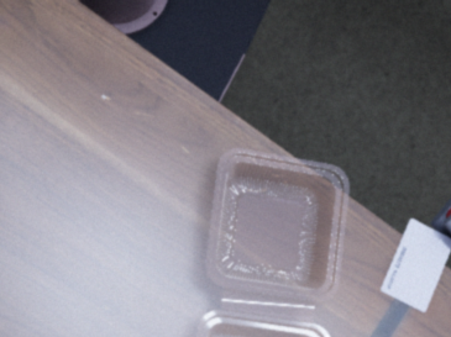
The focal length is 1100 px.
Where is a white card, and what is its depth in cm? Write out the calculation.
Position in the image: (424, 243)
Opposite edges: (402, 302), (432, 229)
Span in pixels = √((432 - 402)² + (302 - 229)²) = 79 px
True span ≈ 8.5 cm
Distance from the camera = focal length · true span / span in pixels = 1100 · 8.5 / 79 = 118.4 cm
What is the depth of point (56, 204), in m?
1.074
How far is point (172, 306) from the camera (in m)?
1.088
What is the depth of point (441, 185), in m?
2.117
